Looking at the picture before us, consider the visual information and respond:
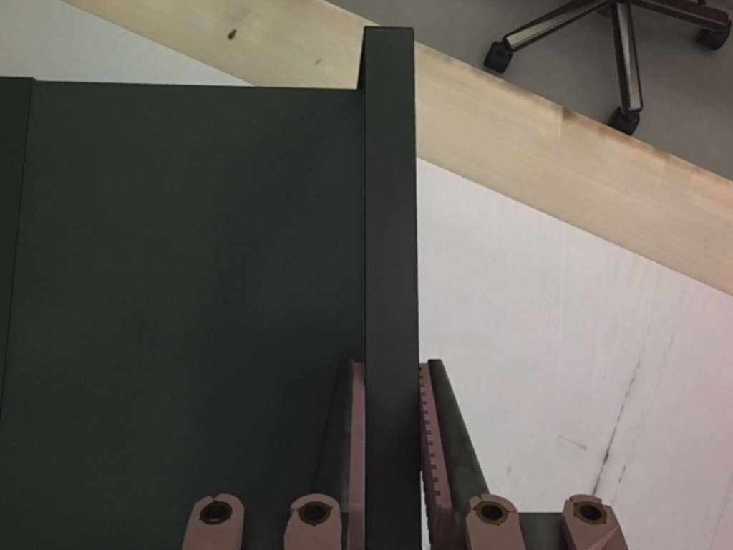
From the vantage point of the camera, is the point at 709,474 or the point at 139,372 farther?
the point at 709,474

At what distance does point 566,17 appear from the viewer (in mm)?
1121

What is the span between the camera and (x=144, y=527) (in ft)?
0.635

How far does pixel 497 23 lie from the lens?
1.215 m

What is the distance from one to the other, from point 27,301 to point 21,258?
0.047 ft

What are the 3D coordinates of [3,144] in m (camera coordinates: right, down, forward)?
(-0.120, -0.043, 0.210)

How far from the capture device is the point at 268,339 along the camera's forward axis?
20.5 cm

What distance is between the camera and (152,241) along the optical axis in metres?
0.208

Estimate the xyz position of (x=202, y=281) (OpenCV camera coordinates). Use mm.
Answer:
(-53, 2, 206)

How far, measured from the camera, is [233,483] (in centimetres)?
19.7

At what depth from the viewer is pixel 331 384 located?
0.203 metres

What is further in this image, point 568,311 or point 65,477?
point 568,311

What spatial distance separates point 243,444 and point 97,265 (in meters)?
0.074

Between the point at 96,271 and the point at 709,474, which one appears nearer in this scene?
the point at 96,271

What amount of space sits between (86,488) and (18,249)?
79 mm

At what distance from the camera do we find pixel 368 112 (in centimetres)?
17.9

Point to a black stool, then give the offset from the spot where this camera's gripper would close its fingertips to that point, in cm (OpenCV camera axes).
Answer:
(714, 38), offset (64.3, -47.6, 100.8)
